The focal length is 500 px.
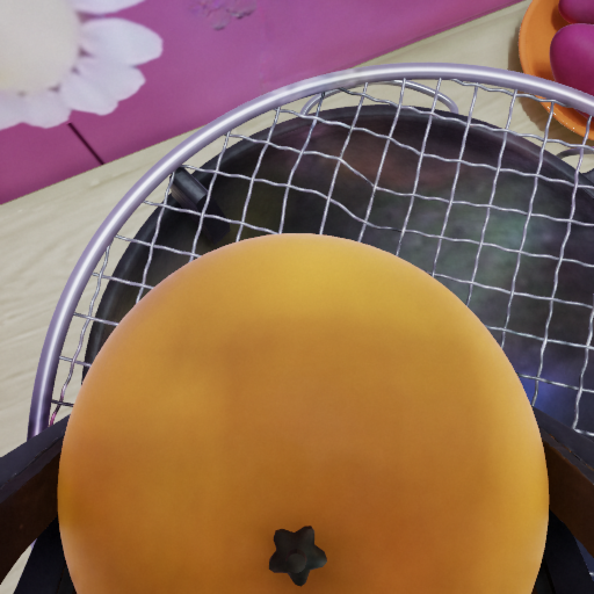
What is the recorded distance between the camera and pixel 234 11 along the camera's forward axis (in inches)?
11.67

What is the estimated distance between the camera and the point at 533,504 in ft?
0.21

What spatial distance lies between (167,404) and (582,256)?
214mm

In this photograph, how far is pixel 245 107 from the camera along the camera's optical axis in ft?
0.59

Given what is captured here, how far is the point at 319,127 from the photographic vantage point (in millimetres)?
211

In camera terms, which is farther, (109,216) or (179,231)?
(179,231)

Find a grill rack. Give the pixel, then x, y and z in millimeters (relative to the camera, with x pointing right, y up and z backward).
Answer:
(527, 85), at (84, 77, -182)

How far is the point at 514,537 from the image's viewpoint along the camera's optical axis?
6.0 cm

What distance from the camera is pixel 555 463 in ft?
0.24

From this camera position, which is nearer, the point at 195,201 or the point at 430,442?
the point at 430,442

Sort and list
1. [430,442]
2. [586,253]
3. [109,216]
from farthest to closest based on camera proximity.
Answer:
1. [586,253]
2. [109,216]
3. [430,442]

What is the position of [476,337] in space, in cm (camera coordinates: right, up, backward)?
(2.4, -0.5, -6.8)

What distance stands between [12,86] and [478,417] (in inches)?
12.49

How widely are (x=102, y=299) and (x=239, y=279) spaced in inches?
5.84

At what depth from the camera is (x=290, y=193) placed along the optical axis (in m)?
0.23

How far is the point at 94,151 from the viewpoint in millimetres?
363

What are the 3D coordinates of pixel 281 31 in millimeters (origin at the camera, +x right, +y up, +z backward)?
(-10, 172, -325)
